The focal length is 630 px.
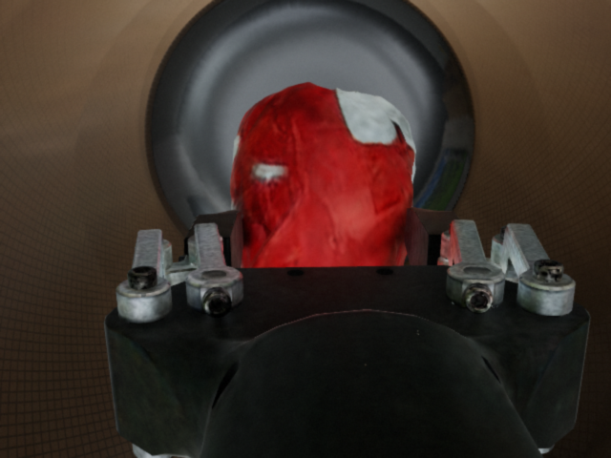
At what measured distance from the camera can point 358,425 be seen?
66 millimetres

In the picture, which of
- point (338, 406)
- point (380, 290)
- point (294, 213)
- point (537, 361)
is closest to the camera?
point (338, 406)

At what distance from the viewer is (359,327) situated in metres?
0.088

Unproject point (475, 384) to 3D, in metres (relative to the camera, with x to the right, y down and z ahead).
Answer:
(0.022, 0.020, 0.081)

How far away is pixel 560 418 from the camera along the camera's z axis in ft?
0.391

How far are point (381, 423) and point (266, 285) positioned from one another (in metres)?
0.070

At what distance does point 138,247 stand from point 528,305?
0.082m

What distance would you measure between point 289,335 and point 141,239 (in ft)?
0.219

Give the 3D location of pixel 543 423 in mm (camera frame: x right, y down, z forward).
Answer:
(43, 35, 115)

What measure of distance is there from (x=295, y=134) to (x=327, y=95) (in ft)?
0.056

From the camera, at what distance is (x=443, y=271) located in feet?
0.464

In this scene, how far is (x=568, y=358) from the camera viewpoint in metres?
0.115

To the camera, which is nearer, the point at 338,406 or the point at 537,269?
the point at 338,406

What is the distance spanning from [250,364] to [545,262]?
63mm

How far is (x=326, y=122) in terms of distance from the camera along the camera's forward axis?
19.8 centimetres

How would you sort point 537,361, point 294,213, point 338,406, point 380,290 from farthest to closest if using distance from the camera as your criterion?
point 294,213 > point 380,290 > point 537,361 > point 338,406

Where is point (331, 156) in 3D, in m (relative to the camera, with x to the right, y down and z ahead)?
(0.008, -0.023, 0.197)

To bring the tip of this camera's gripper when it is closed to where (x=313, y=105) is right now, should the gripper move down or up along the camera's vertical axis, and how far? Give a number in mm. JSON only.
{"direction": "up", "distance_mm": 32}

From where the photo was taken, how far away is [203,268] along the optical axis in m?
0.127

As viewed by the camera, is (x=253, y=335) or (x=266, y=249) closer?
(x=253, y=335)

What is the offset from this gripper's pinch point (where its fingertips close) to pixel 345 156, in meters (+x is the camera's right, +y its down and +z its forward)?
(0.006, -0.015, -0.037)

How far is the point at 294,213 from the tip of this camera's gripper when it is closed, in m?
0.037

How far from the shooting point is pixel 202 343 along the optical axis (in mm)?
110

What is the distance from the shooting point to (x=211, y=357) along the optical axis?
0.348 ft

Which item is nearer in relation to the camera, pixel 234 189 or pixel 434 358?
pixel 434 358

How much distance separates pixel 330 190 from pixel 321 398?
0.424ft

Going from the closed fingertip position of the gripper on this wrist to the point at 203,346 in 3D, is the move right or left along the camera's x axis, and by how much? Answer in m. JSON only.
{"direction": "left", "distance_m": 0.024}
